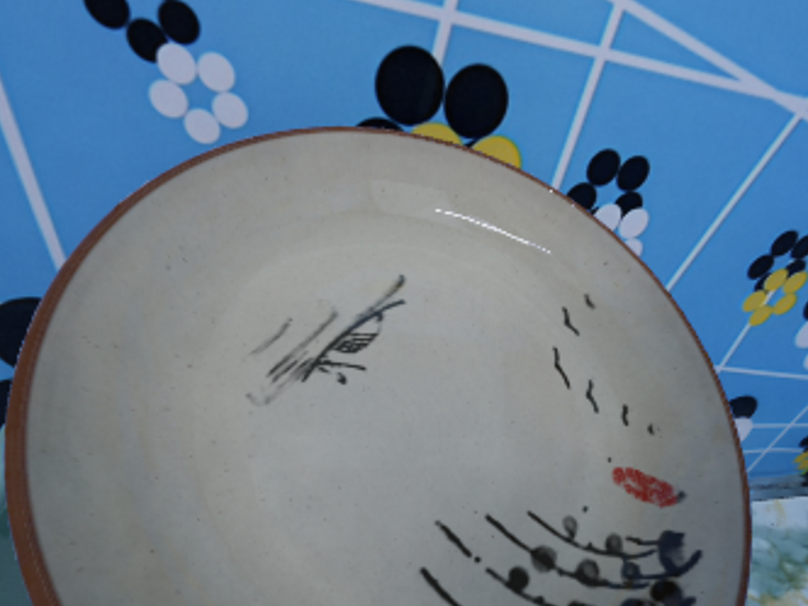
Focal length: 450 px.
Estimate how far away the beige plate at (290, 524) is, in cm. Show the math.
Physical size ≈ 16.9 cm
Opposite edges: (5, 484), (749, 484)
Apparent size = 749 - 5 = 744 px
Distance from the camera = focal length × physical size / apparent size = 450 × 16.9 / 744 = 10.2 cm
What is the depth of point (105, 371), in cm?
9.5
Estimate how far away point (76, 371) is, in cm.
8.9
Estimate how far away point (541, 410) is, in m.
0.149
